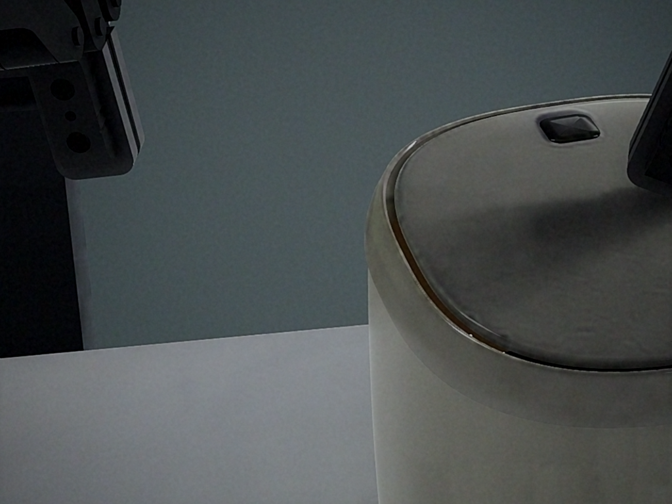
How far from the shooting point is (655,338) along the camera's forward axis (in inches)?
20.50

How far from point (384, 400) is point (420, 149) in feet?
0.230

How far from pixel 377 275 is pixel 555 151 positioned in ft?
0.212

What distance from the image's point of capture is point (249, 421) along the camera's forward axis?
0.720 metres

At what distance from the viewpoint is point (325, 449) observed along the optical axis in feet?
2.315

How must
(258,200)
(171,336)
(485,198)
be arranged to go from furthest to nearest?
(258,200) → (171,336) → (485,198)

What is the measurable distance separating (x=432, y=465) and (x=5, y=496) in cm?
19.0

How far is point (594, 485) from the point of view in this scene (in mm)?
524

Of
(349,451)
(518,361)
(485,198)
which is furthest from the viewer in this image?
(349,451)

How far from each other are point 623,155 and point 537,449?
0.341ft

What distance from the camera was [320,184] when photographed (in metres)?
2.458

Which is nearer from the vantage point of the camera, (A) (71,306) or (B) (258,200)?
(A) (71,306)

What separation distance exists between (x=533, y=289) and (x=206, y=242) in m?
1.831

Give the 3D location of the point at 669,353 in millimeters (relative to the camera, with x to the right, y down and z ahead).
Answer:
(78, 24, 516)

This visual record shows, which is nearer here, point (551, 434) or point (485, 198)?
point (551, 434)

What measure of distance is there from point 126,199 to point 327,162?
233 millimetres

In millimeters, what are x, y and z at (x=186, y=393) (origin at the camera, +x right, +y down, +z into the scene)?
(-50, 47, 735)

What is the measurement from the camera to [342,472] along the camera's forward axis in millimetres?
695

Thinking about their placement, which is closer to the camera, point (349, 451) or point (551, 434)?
point (551, 434)

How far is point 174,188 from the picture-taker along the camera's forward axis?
246.0 centimetres

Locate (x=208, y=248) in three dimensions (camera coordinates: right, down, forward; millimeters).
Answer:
(-136, -4, 2349)

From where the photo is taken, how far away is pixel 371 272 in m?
0.572

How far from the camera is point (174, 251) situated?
234.5 cm
